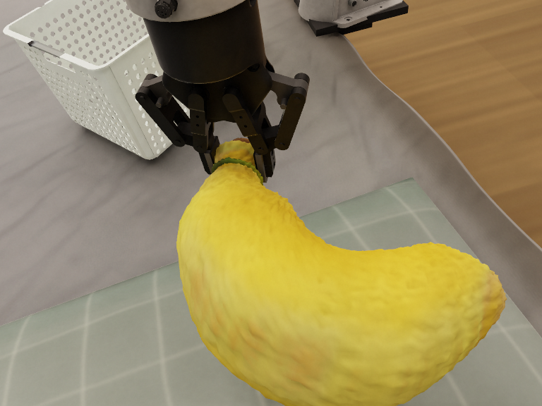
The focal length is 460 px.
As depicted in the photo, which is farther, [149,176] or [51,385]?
[149,176]

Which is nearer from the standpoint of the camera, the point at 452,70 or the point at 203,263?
the point at 203,263

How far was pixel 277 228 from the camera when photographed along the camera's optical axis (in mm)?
308

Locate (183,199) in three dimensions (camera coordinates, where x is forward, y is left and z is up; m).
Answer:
(0.719, 0.137, 0.006)

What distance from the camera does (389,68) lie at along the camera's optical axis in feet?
5.760

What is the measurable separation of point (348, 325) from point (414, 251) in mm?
76

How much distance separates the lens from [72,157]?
2.682 ft

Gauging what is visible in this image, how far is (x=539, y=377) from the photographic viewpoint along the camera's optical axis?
42.0cm

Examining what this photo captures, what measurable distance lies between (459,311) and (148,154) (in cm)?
58.3

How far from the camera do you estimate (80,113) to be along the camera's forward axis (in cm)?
79.4

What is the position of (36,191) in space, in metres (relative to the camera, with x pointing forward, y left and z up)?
(0.774, 0.399, 0.020)

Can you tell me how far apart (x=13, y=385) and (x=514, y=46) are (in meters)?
1.907

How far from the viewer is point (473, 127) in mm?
1498

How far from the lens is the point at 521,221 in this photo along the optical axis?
1.252 metres

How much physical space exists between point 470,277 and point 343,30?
0.808 metres

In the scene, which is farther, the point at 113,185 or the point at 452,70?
the point at 452,70

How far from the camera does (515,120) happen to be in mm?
1496
